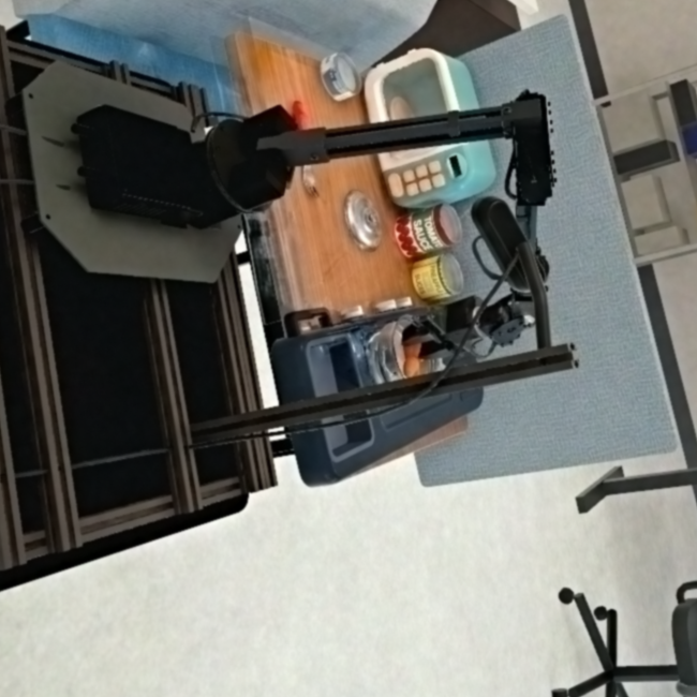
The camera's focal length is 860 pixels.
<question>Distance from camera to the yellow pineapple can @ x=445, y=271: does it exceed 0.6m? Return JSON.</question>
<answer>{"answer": true}</answer>
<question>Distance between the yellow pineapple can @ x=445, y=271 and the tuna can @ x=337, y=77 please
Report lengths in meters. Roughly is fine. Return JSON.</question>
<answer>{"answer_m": 0.3}</answer>
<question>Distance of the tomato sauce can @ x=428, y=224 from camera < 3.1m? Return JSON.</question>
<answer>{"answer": true}</answer>
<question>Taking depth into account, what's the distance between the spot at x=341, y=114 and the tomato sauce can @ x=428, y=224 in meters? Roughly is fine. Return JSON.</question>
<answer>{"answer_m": 0.2}</answer>
